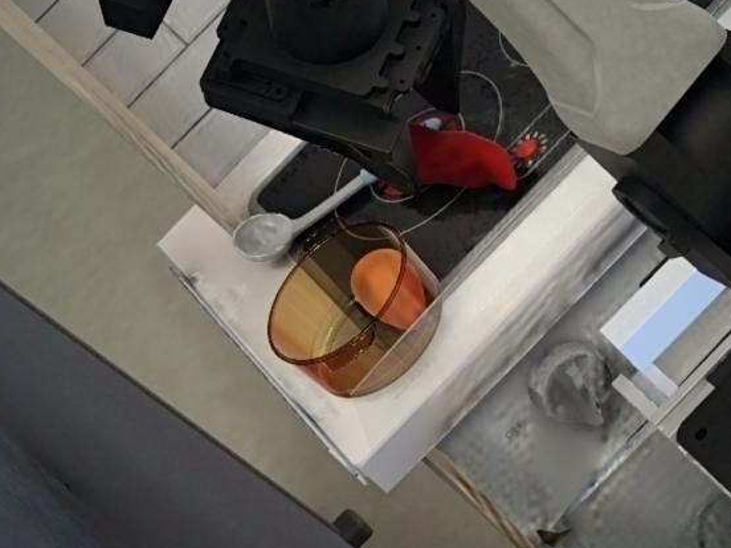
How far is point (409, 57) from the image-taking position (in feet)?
5.824

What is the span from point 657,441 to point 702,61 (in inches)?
17.07

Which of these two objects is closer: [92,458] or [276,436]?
[92,458]

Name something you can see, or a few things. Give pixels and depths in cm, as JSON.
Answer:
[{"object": "spoon", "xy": [257, 234], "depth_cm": 194.7}, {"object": "red chili pepper", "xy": [465, 158], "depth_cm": 184.7}]

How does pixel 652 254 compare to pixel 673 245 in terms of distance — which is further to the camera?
pixel 652 254

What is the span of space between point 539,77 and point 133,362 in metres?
1.792

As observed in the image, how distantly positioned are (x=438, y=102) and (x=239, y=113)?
0.385 feet

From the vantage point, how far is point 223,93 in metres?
1.788

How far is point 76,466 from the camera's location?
2251 millimetres

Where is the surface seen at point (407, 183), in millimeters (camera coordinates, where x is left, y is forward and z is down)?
(-21, 1835, -45)

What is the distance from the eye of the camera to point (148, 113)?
198.9 centimetres

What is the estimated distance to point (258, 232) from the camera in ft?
6.390

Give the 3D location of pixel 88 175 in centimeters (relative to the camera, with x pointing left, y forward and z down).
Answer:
(26.1, 349.0, -9.3)

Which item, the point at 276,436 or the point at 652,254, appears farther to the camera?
the point at 276,436

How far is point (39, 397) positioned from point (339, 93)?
659mm

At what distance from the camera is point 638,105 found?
1458mm

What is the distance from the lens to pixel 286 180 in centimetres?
197.4

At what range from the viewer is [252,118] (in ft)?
5.915
